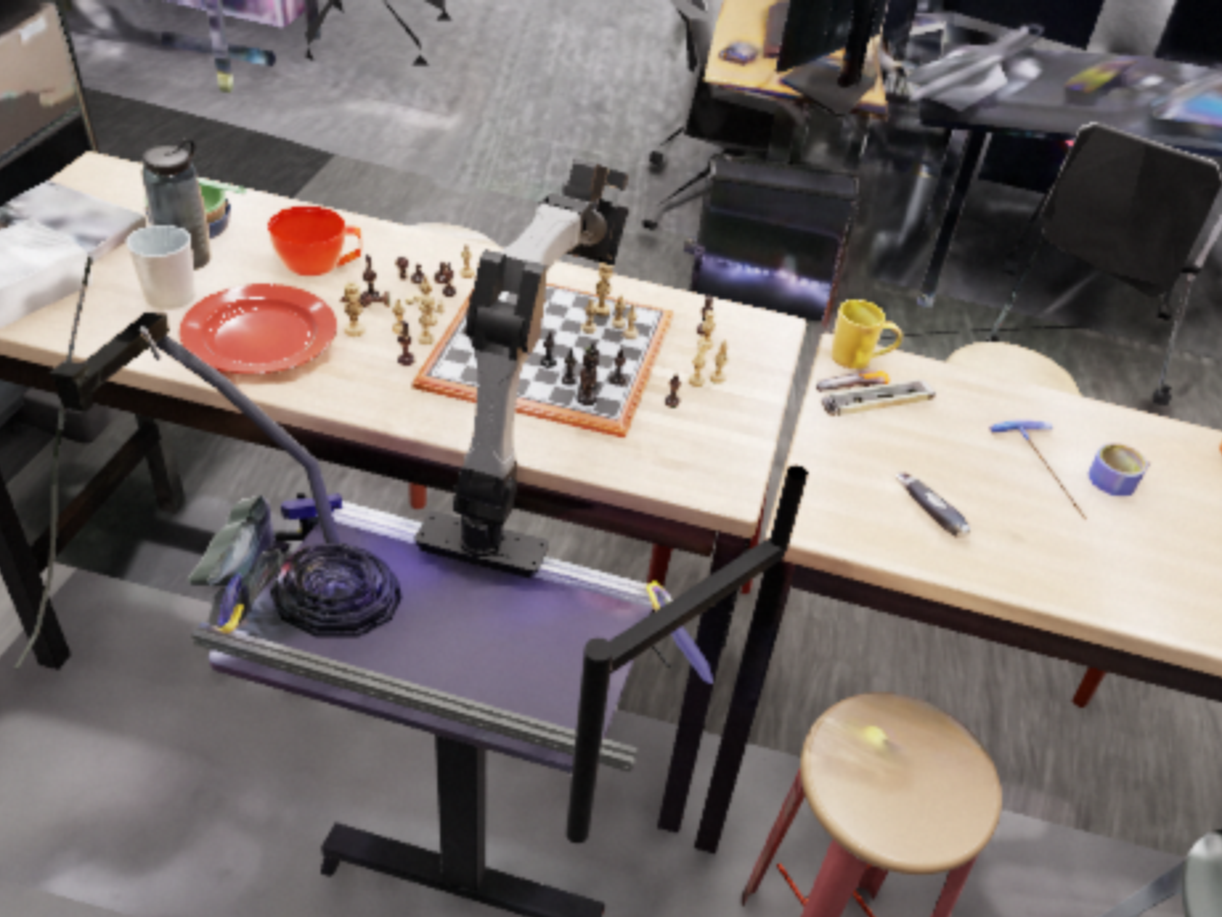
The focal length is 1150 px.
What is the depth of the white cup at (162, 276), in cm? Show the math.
Real span ≈ 14.8 cm
Opposite edges: (156, 225), (167, 309)
Span in pixels = √((167 - 156)² + (309 - 225)²) = 85 px
Depth = focal length × real span / span in pixels = 1150 × 14.8 / 85 = 200.2 cm
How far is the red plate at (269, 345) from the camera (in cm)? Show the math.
Real span ≈ 25.7 cm
Opposite edges: (178, 328), (336, 328)
Span in pixels = 336 - 178 = 158 px
Depth = focal length × real span / span in pixels = 1150 × 25.7 / 158 = 187.1 cm
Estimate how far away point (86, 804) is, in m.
2.36
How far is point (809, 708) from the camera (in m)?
2.80
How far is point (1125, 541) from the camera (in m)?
1.92
